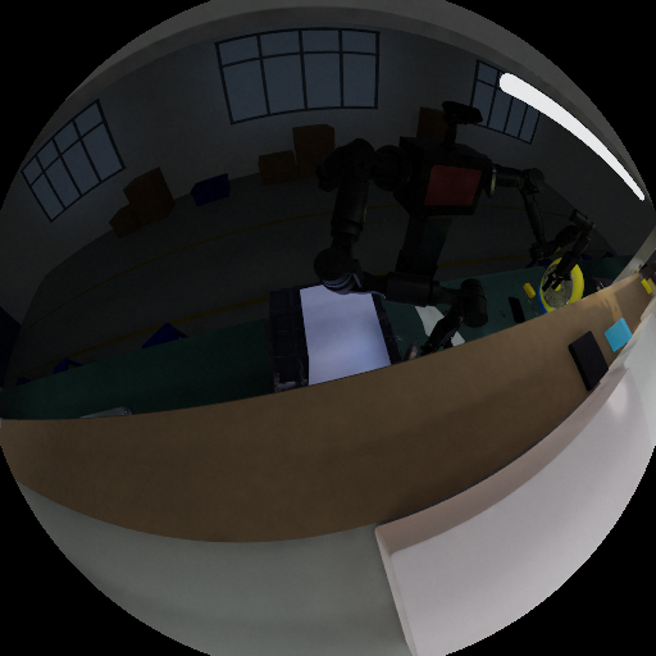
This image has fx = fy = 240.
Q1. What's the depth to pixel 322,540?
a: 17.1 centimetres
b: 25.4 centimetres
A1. a: 17.1 centimetres

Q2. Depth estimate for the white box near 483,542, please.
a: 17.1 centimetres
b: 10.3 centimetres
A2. b: 10.3 centimetres

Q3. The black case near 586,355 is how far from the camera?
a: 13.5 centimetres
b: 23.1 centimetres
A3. b: 23.1 centimetres

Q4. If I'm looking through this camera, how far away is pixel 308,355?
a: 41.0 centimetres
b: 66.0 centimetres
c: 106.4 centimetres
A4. b: 66.0 centimetres

